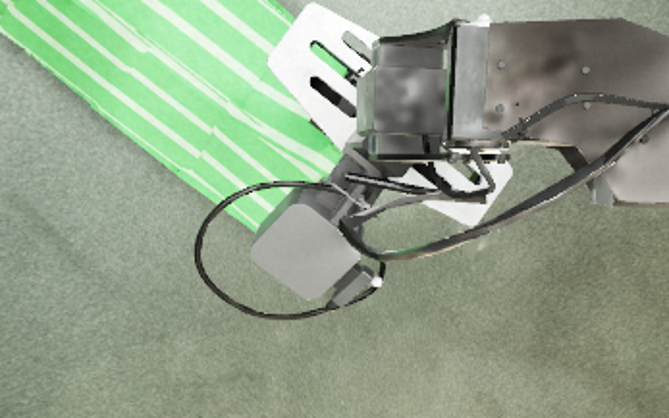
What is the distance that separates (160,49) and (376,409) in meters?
0.368

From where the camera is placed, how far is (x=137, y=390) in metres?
0.659

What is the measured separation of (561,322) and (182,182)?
0.376 meters

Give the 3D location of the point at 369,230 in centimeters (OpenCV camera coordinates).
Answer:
(3.1, 1.9, 67.4)

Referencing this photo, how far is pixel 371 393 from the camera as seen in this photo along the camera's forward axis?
69.6 cm

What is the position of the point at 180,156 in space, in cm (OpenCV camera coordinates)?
(-12.0, -4.0, 61.0)

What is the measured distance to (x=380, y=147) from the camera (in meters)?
0.354

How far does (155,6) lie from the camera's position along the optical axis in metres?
0.561

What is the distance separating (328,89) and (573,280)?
1.265ft

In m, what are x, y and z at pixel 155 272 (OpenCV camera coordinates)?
(-0.150, 0.054, 0.648)

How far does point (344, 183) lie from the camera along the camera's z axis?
0.401 m

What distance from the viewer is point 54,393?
648 mm

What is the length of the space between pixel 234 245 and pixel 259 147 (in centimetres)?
11.7

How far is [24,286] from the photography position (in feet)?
2.075

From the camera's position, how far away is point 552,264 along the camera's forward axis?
0.709 meters

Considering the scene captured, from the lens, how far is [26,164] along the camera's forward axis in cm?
62.1
